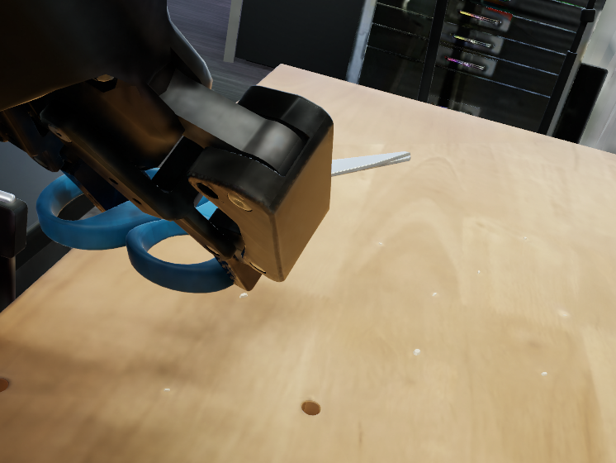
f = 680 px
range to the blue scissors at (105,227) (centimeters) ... 24.1
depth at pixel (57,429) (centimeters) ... 27.4
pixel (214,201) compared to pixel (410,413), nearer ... pixel (214,201)
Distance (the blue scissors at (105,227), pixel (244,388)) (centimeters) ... 11.1
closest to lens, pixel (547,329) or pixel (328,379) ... pixel (328,379)
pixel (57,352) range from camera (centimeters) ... 31.1
